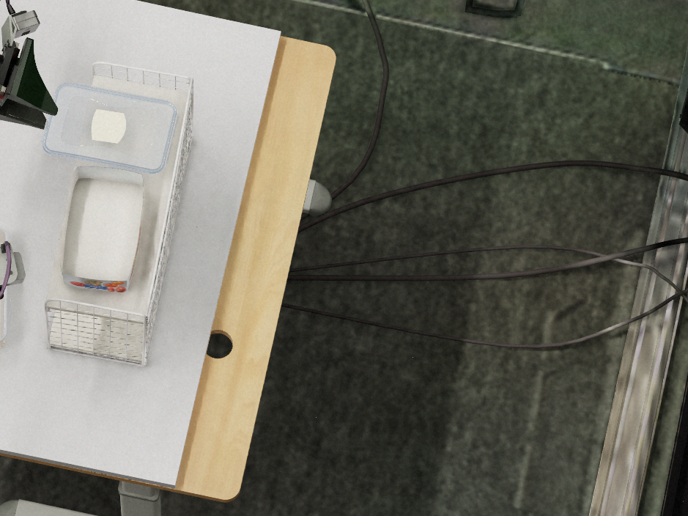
Prompt: Can you estimate how far the spot at (589, 204) is from the card sleeve at (80, 284)?
Response: From the card sleeve at (80, 284) to the spot at (589, 204) it is 4.3 ft.

Prompt: Can you estimate how far the spot at (613, 426) is from the spot at (379, 264)?
Response: From the spot at (379, 264) to the spot at (613, 426) it is 1.7 ft.

Prompt: Can you estimate how far the spot at (620, 336) is from the spot at (217, 311)?
Response: From the spot at (217, 311) to the spot at (620, 336) it is 3.2 ft.

Prompt: Can you estimate how far the spot at (534, 410) is from the spot at (275, 265)?
Response: From the spot at (275, 265) to the spot at (534, 410) it is 2.5 ft.

